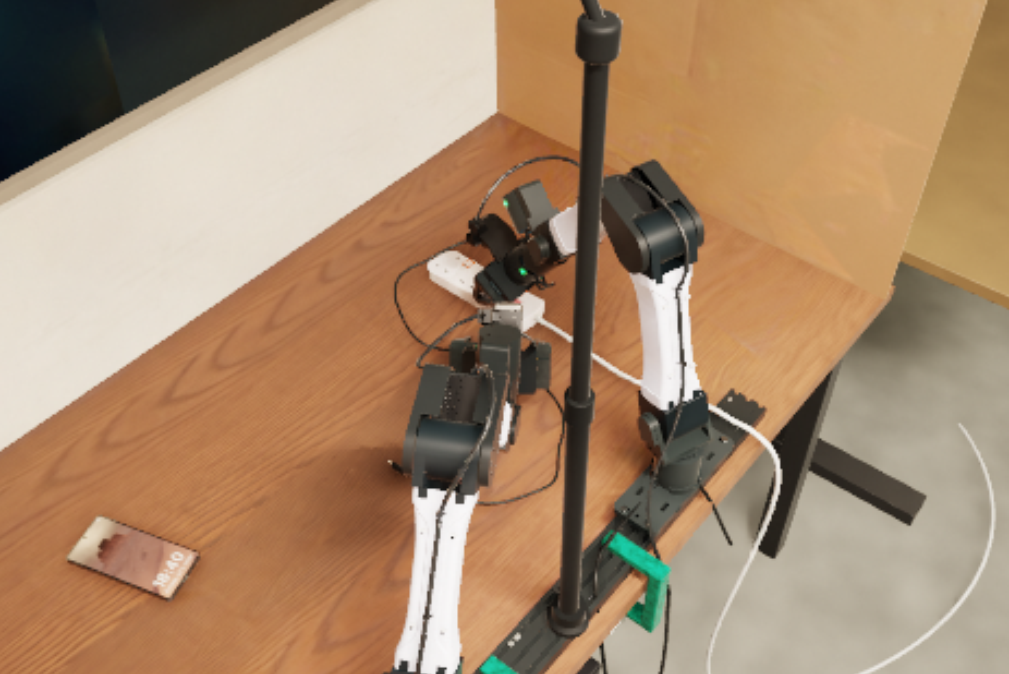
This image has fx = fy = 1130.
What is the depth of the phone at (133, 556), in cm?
150.7
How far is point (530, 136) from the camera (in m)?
2.175
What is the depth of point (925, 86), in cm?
159.9
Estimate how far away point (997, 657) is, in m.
2.198
